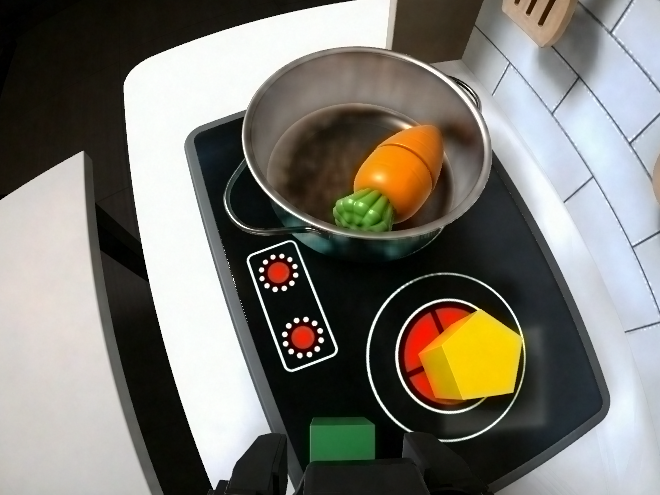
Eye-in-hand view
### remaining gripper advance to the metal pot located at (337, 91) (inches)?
around 2.8 inches

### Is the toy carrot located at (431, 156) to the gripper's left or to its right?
right

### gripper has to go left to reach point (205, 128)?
yes

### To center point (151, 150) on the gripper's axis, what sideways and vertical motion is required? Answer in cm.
left: 12.8 centimeters; up: 16.1 centimeters

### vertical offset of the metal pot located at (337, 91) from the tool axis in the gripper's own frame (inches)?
up: 7.4 inches

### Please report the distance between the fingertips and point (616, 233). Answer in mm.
around 202 millimeters

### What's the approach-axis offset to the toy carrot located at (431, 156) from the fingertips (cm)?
around 3.5 centimeters

